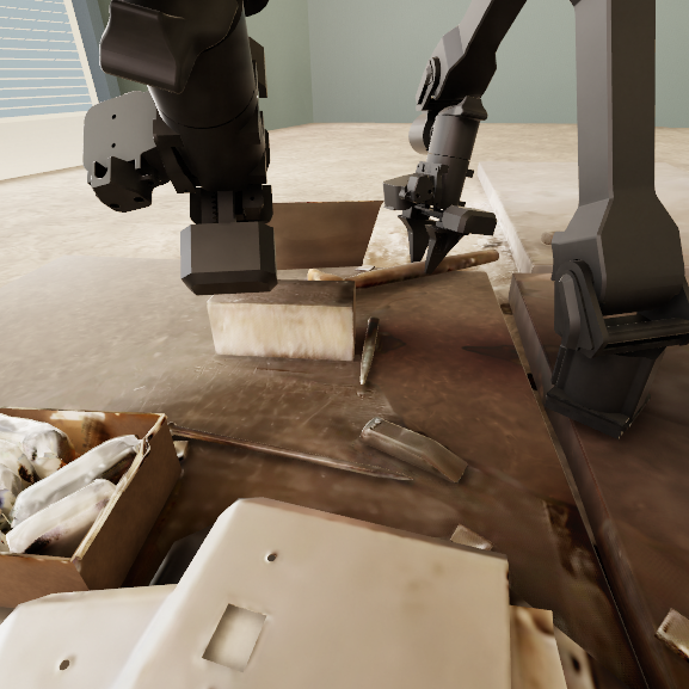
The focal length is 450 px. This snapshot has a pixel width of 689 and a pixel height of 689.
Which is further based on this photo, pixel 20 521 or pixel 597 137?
pixel 597 137

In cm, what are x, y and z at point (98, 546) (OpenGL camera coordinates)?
(-13.7, -11.2, -24.3)

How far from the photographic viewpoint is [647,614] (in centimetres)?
24.9

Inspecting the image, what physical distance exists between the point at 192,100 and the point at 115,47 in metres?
0.04

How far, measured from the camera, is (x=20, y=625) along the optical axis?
0.21m

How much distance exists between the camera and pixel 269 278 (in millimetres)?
296

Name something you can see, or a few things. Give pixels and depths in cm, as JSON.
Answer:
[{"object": "cold chisel", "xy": [410, 453], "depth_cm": 34.0}, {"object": "rectangular block", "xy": [284, 318], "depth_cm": 46.4}, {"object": "small metal scrap", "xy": [675, 635], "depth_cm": 23.4}, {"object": "wrapped packet", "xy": [48, 443], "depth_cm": 29.4}]

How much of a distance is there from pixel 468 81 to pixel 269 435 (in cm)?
48.1

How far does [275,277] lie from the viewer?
0.987ft

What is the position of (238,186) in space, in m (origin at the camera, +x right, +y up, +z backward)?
(-0.072, 0.105, -0.302)

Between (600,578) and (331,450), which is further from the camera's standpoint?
(331,450)

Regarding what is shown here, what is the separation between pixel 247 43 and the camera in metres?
0.22

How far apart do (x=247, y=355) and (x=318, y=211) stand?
0.587ft

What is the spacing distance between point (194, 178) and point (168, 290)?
1.314 feet

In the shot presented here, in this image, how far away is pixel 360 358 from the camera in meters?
0.48

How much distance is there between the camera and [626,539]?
28.9cm

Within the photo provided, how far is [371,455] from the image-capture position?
35.7 cm

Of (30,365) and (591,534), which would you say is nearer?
(591,534)
